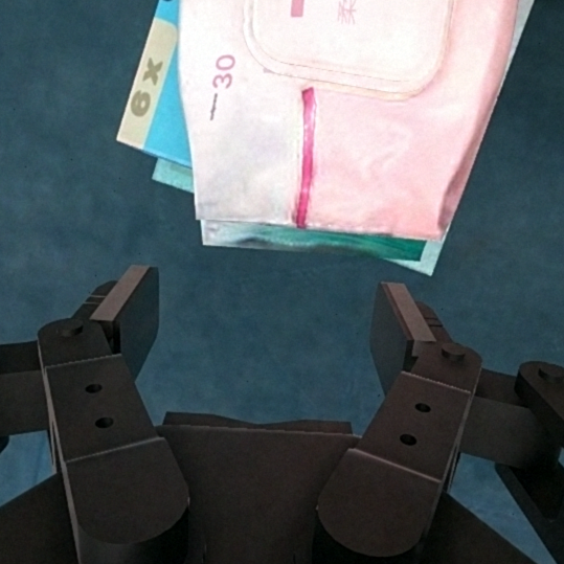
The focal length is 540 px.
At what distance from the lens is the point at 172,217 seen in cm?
38.6

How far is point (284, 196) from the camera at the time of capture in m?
0.175

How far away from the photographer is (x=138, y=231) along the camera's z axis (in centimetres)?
38.8

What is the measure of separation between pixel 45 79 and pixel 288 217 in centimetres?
28.6

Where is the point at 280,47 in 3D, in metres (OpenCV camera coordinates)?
(0.000, -0.067, 0.151)

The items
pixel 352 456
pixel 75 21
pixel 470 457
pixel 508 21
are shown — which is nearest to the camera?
pixel 352 456

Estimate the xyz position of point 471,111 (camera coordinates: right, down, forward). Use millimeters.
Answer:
(59, -53, 166)

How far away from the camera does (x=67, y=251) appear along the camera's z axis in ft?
1.280

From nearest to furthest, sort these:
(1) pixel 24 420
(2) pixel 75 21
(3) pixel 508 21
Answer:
1. (1) pixel 24 420
2. (3) pixel 508 21
3. (2) pixel 75 21

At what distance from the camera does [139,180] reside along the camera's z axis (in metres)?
0.383

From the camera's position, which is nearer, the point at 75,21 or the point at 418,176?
the point at 418,176

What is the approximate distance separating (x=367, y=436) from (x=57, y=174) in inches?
14.33

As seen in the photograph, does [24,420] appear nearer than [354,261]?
Yes

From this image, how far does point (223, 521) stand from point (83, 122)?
365 millimetres

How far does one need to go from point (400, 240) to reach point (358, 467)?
0.154 metres

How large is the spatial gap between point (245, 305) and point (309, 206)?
0.224 m

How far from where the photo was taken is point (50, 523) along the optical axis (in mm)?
68

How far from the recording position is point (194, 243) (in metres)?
0.388

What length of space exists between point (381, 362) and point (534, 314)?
0.295 m

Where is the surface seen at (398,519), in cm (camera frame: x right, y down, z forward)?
(1.3, 2.6, 6.1)

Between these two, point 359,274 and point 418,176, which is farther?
point 359,274

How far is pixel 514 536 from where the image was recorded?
1.357 ft

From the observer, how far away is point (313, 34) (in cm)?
15.1
